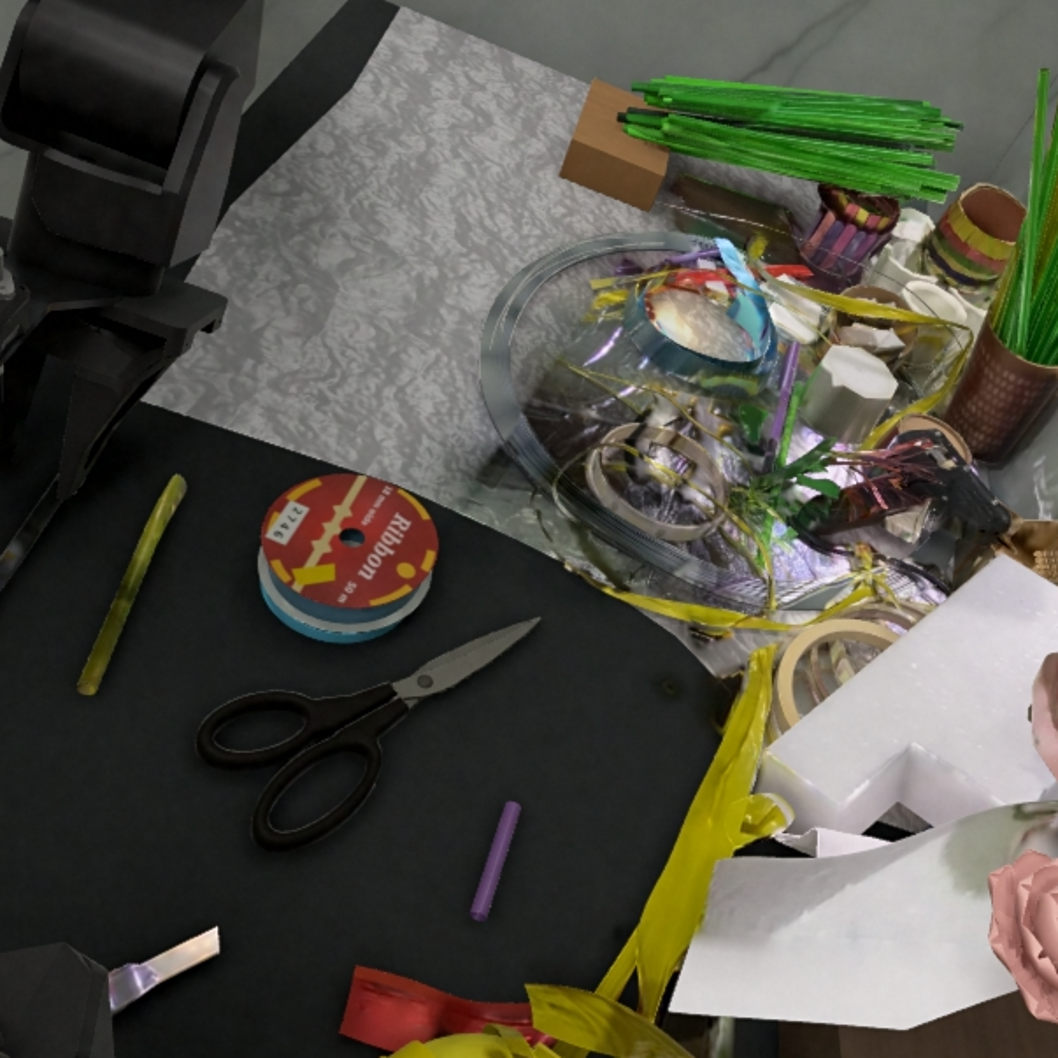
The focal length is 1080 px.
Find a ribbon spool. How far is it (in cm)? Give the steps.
Pixel: (339, 583)
Endpoints: (257, 557), (436, 557)
Span in the image = 436 − 257 = 179 px
True span ≈ 8.1 cm
Depth = focal length × true span / span in the image = 1080 × 8.1 / 179 = 48.9 cm
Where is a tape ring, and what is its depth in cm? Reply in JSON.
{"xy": [679, 443], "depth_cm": 67.3}
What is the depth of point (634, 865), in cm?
47.1
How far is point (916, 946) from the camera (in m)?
0.348
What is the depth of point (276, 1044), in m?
0.374
